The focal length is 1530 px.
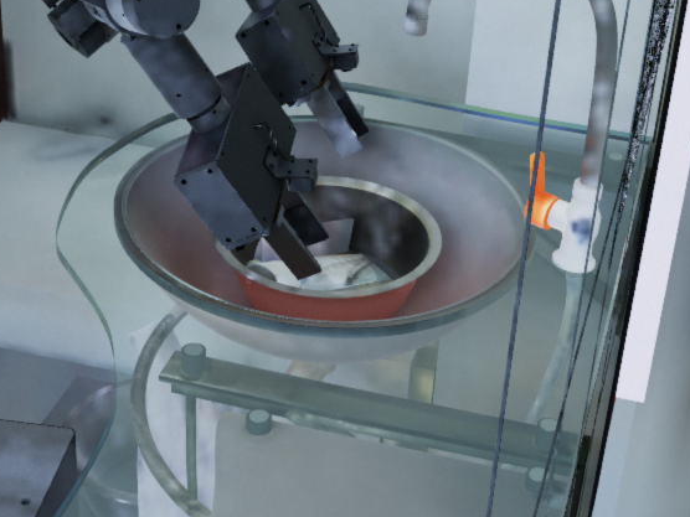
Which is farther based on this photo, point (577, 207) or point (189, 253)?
point (189, 253)

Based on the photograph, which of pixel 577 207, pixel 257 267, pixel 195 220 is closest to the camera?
pixel 577 207

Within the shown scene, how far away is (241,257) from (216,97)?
29.8cm

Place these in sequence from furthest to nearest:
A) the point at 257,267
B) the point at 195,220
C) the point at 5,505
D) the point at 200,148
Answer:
the point at 5,505 → the point at 195,220 → the point at 257,267 → the point at 200,148

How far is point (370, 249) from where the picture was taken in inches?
64.04

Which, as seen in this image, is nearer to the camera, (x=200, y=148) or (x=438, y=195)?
(x=200, y=148)

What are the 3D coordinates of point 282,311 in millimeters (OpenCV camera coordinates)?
(-60, 51, 1487)

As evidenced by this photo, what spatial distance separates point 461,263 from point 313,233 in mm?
214

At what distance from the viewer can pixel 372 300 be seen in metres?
1.473

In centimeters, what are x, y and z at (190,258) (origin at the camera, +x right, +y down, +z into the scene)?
(-15.7, 0.0, 157.1)

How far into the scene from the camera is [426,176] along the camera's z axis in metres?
1.660

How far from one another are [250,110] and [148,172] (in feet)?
0.822

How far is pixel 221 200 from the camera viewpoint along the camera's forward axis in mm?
1293

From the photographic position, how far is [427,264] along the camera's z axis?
1491 mm

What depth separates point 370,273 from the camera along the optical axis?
5.218 ft

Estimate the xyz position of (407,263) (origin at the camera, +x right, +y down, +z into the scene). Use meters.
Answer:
(0.065, 0.005, 1.585)

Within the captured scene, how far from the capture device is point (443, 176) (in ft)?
5.412

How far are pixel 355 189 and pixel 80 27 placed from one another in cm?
35.7

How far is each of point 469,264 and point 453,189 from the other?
106mm

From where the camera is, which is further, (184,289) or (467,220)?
(467,220)

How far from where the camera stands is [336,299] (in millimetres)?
1457

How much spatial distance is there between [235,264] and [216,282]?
0.335ft

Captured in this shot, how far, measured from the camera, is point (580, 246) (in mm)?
1431
